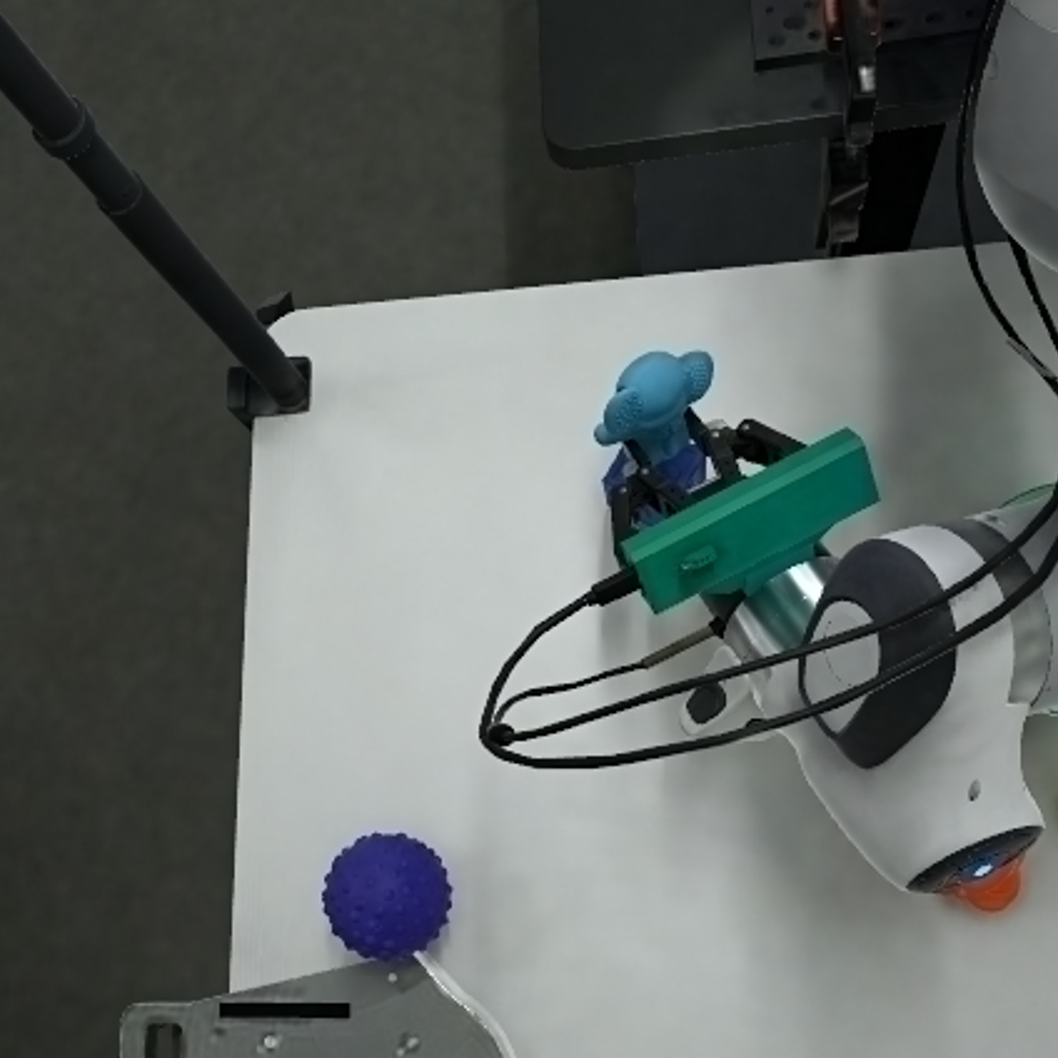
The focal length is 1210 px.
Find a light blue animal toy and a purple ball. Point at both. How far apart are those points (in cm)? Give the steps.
Light blue animal toy: at (662, 405), depth ≈ 72.7 cm
Purple ball: at (393, 884), depth ≈ 77.8 cm
Gap across the image ≈ 34.2 cm
Depth gap = 77.8 - 72.7 = 5.1 cm
Total distance = sqrt(gap across the image^2 + depth gap^2) = sqrt(34.2^2 + 5.1^2) = 34.6 cm
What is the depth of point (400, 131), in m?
1.869
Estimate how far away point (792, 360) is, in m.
0.891
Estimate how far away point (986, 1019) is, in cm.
76.9
